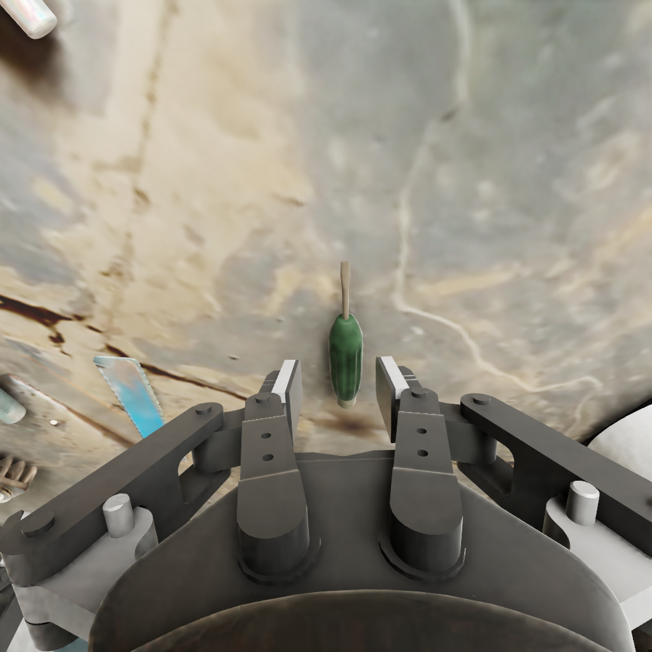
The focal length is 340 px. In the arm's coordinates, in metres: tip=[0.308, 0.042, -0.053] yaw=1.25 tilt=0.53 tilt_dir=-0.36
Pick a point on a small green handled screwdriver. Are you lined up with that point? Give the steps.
Small green handled screwdriver: pixel (345, 364)
Where the gripper would land: (338, 367)
Gap right in the image ≈ 0.003 m
Gap up in the image ≈ 0.002 m
Image right, in the arm's axes = (cos(yaw), sin(yaw)) = (cos(1.25), sin(1.25)) = (0.315, 0.949)
Image up, in the arm's axes = (-sin(yaw), cos(yaw)) = (-0.949, 0.315)
Move = gap right · image right + gap up · image up = 0.003 · (0.315, 0.949) + 0.002 · (-0.949, 0.315) = (-0.001, 0.003) m
Target = tip + move = (0.308, 0.042) + (-0.001, 0.003) = (0.307, 0.045) m
Length of the move = √((-0.001)² + 0.003²) = 0.003 m
Lined up (within 0.02 m)? 0.003 < 0.02, so yes
